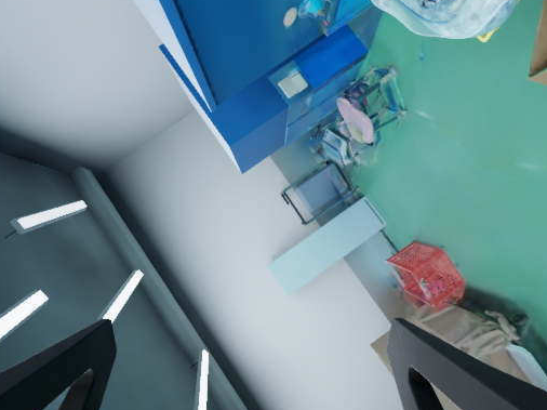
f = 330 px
### Camera-to-surface at (278, 58) range? Round it. Use a full sentence.
The depth at the surface at (278, 58) is 1.8 meters.

### Compute the depth of the surface at (228, 78) in camera coordinates. Round it. Use a full sentence.
The z-distance from the camera to the surface at (228, 78) is 1.7 meters.

### What's the 3D distance the surface at (278, 58) to the surface at (243, 39)? Round it. Use a full sentence.
The distance from the surface at (278, 58) to the surface at (243, 39) is 0.4 meters.

### depth of the surface at (243, 39)
Round it. Use a full sentence.
The surface at (243, 39) sits 1.5 meters from the camera.

### What's farther from the viewpoint: the surface at (479, 373) or the surface at (259, 61)? Use a full sentence.
Between the surface at (479, 373) and the surface at (259, 61), the object deeper in the scene is the surface at (259, 61).

### distance the surface at (479, 373) and the surface at (237, 13)
Round it. Use a full sentence.
The segment joining the surface at (479, 373) and the surface at (237, 13) has a length of 1.4 meters.

### How far is the surface at (259, 61) located from the surface at (5, 385)? Round it. Use a full sentence.
The straight-line distance between the surface at (259, 61) and the surface at (5, 385) is 1.8 meters.

